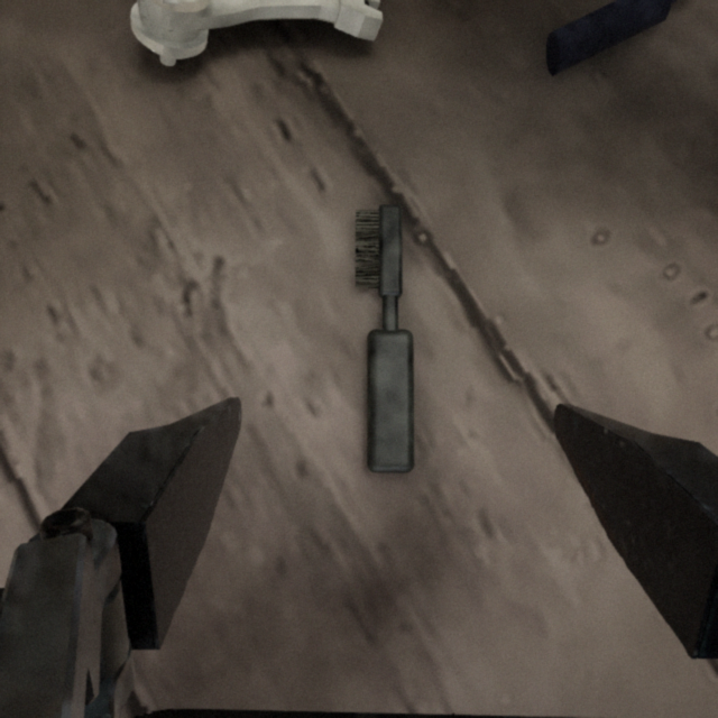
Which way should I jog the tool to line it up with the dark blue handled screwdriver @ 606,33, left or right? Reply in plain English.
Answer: Aligning the TCP with the dark blue handled screwdriver @ 606,33 requires a shift to the right.
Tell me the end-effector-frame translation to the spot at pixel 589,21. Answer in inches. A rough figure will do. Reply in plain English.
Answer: The hand-frame displacement from the fingertips to the spot at pixel 589,21 is 3 inches to the right, 4 inches up and 5 inches forward.
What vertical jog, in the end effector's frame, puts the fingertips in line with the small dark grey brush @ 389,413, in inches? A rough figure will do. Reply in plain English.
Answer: The gripper's vertical error to the small dark grey brush @ 389,413, expressed in its own frame, is 1 inch down.
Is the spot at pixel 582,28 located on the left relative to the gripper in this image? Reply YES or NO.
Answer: NO.
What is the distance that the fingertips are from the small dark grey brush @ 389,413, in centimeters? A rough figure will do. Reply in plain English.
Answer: Measured from the fingertips, the small dark grey brush @ 389,413 is 6 centimeters away.
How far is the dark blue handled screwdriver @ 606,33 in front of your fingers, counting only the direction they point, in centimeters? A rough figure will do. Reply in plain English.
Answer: The forward offset of the dark blue handled screwdriver @ 606,33 from the gripper's fingertips along the approach axis is 12 centimeters.
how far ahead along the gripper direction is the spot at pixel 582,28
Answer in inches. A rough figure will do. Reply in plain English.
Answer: Moving straight along its axis, the tool tip reaches the level of the spot at pixel 582,28 after 5 inches.
